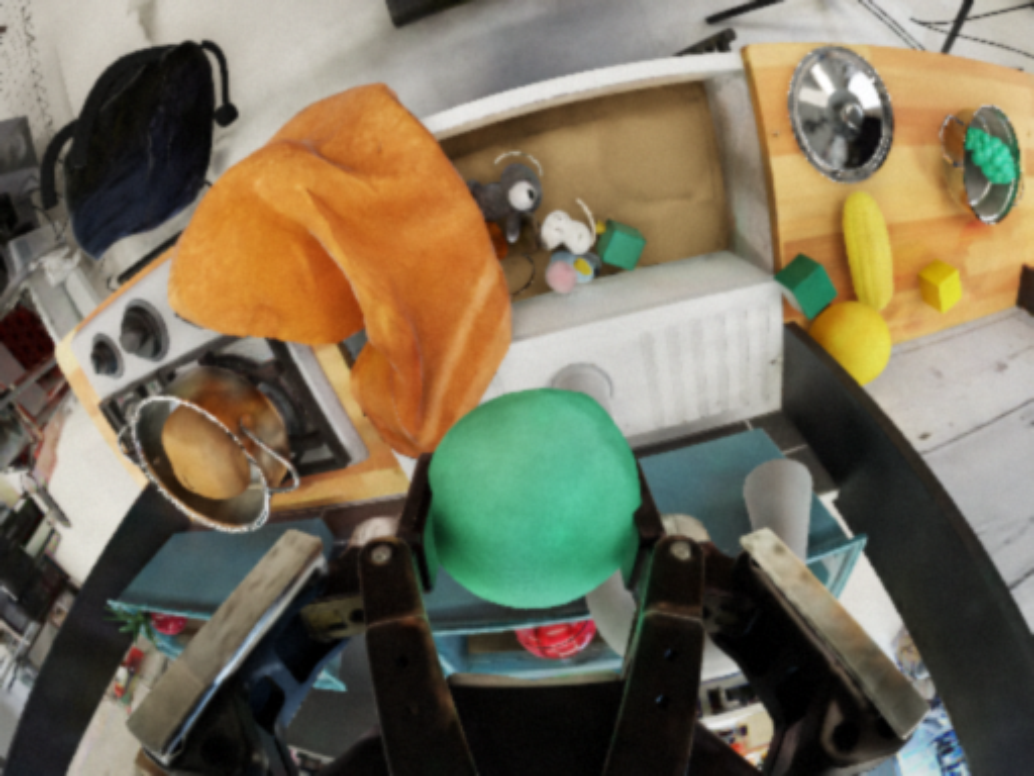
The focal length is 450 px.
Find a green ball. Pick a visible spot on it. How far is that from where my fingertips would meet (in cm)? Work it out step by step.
Where the fingertips would meet: at (528, 468), depth ~ 13.6 cm
Green ball: at (511, 496), depth ~ 9.6 cm
Forward = object depth - fingertip depth = 9.6 - 13.6 = -4.0 cm
Right of the fingertips ~ -0.5 cm
Down from the fingertips ~ -0.1 cm
Straight-line distance = sqrt(forward**2 + right**2 + down**2) = sqrt((-4.0)**2 + (-0.5)**2 + (-0.1)**2) = 4.0 cm
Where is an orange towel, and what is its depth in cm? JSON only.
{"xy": [386, 235], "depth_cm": 26.1}
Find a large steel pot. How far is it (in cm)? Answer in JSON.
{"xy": [227, 407], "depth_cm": 25.0}
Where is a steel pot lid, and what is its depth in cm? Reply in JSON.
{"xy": [847, 148], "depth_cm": 21.3}
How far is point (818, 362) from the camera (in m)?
0.246
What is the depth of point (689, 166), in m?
0.316
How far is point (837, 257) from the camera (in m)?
0.258
